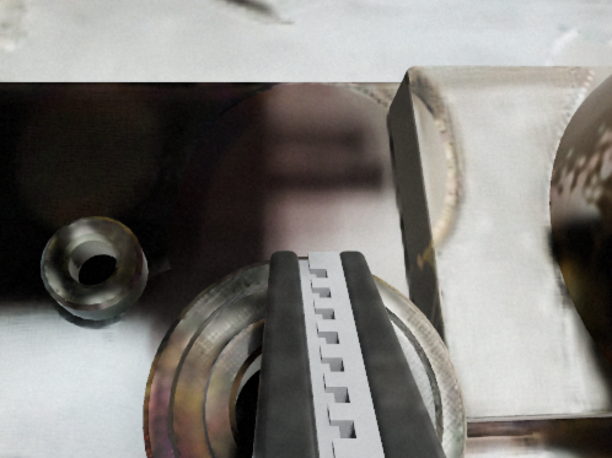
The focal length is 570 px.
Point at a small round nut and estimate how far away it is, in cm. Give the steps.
Position in the image: (97, 236)
Edge pixels: (73, 221), (114, 316)
Size in pixels = √((114 − 73)² + (316 − 221)²) = 103 px
Actual size ≈ 2.0 cm
Depth = focal length × actual size ÷ size in pixels = 570 × 2.0 ÷ 103 = 11.1 cm
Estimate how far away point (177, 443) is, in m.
0.09
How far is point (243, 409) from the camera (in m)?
0.11
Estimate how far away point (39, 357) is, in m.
0.11
